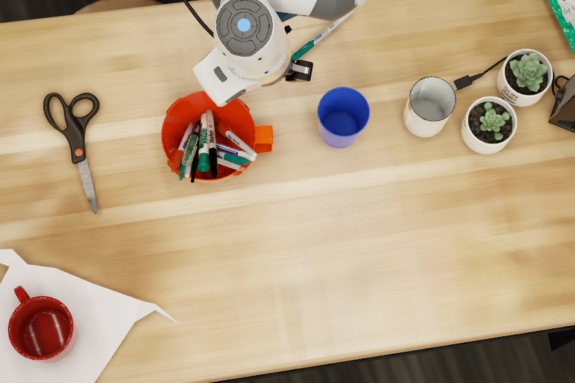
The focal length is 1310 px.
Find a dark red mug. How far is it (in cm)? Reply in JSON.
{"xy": [29, 333], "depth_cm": 186.9}
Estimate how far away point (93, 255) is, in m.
1.92
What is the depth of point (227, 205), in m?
1.96
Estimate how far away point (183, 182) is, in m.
1.96
